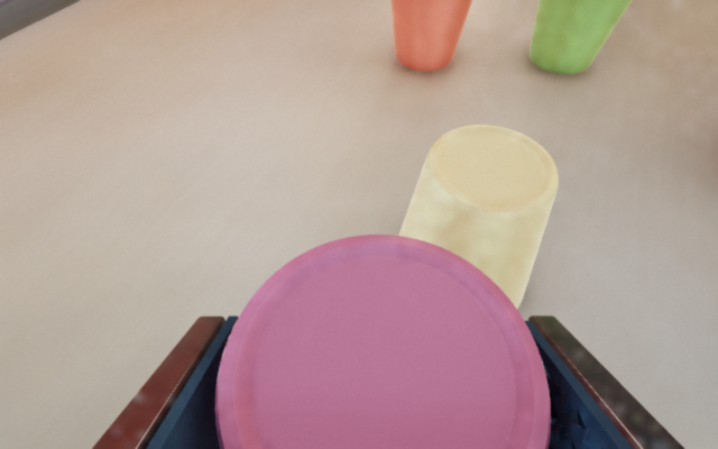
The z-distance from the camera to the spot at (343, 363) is 6.6 cm.
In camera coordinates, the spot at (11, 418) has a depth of 18.6 cm.
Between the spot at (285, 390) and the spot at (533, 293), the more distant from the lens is the spot at (533, 293).
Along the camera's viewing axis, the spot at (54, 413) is 18.7 cm out.
